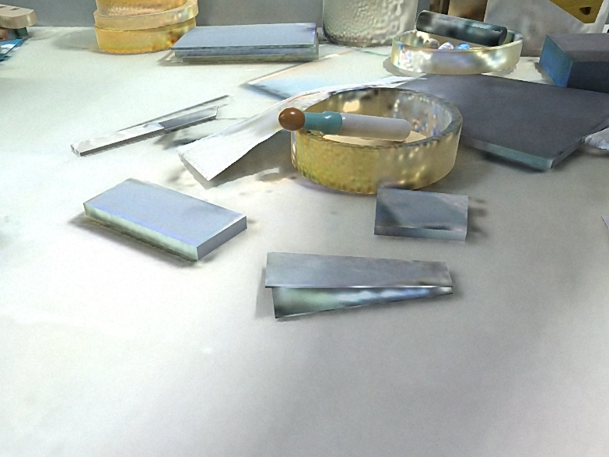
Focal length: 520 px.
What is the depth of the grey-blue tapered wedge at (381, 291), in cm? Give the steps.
Real size ≈ 6.7 cm
Opposite edges: (265, 284), (446, 295)
Apparent size = √((446 − 265)² + (295 − 284)²) = 181 px
Distance from the camera = focal length × real size ÷ apparent size = 520 × 6.7 ÷ 181 = 19.2 cm
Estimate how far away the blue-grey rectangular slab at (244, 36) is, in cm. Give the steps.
Real size ≈ 12.5 cm
Opposite edges: (179, 38), (314, 34)
Apparent size = √((314 − 179)² + (38 − 34)²) = 135 px
Distance from the camera = focal length × real size ÷ apparent size = 520 × 12.5 ÷ 135 = 48.1 cm
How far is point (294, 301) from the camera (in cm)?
19.3
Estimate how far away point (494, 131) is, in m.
0.287
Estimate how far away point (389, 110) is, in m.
0.306
